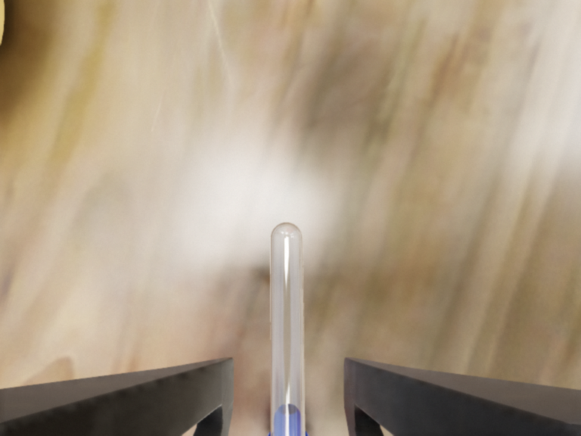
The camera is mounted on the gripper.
- Which lies at the greater depth: the point at 437,281 or the point at 347,364?
= point at 437,281
- Give me the range from the camera to the blue capped test tube at 284,345. In m, please.
= 0.103
- I want to know how far the point at 333,421 is from the camera. In m, please.
= 0.116
- Estimate depth: the point at 550,225. In m, please.
= 0.115
- distance from camera to the point at 219,35, in m?
= 0.115
- Distance, the point at 219,35 to the blue capped test tube at 284,345, in m?
= 0.113
- How long would a straight line from the point at 492,330 to the point at 333,421 be, in m?
= 0.068
